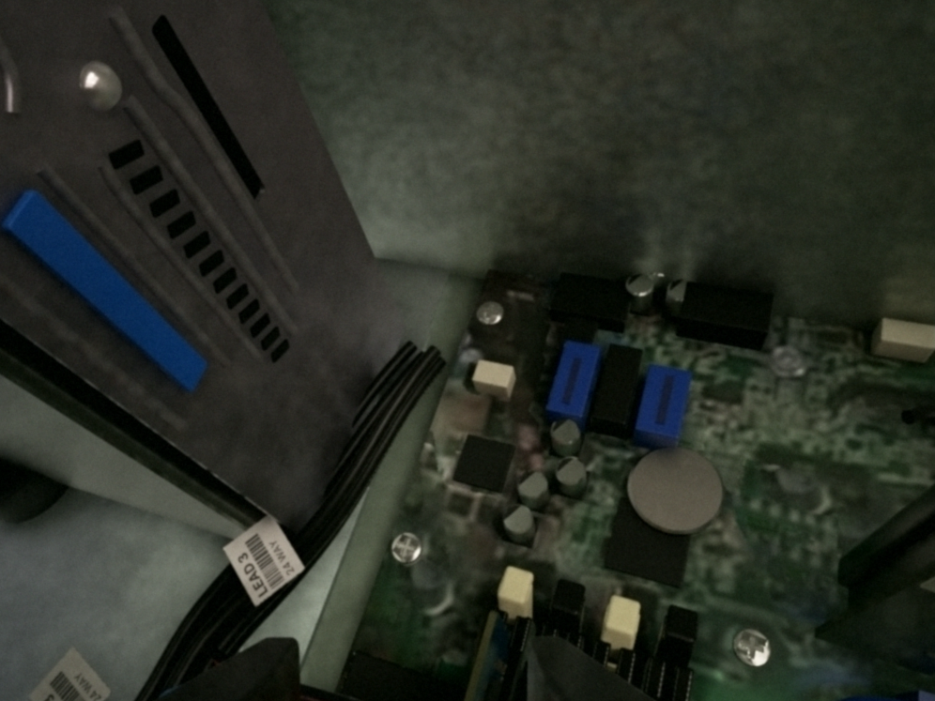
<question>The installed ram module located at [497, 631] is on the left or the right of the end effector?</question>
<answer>Right</answer>
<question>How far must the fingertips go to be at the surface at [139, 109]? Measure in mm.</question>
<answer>Approximately 81 mm</answer>
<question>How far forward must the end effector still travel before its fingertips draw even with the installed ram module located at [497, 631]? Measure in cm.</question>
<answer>Approximately 3.0 cm</answer>
